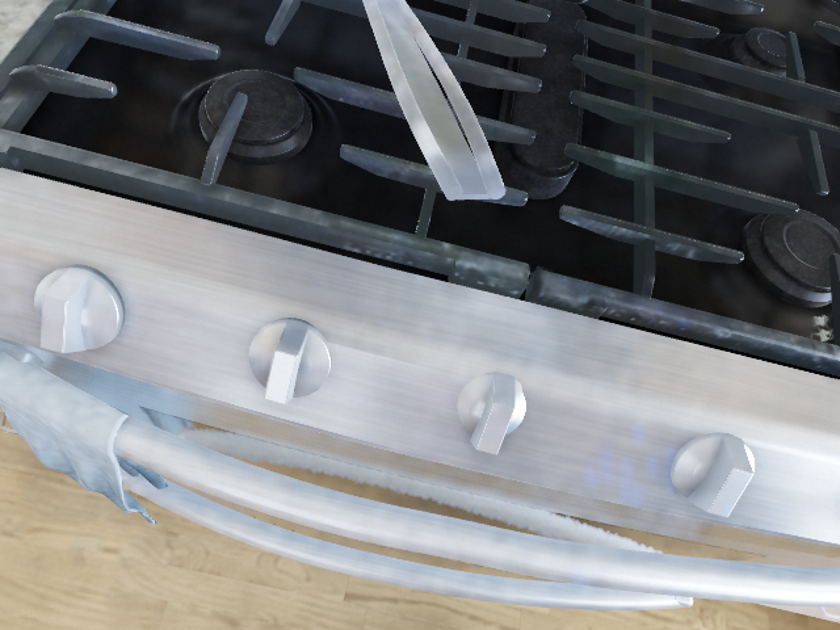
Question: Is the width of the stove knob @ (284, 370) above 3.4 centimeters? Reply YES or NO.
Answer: YES.

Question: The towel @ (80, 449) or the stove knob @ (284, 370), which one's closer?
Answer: stove knob

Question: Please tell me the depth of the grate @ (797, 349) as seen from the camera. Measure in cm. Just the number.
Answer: 38.1

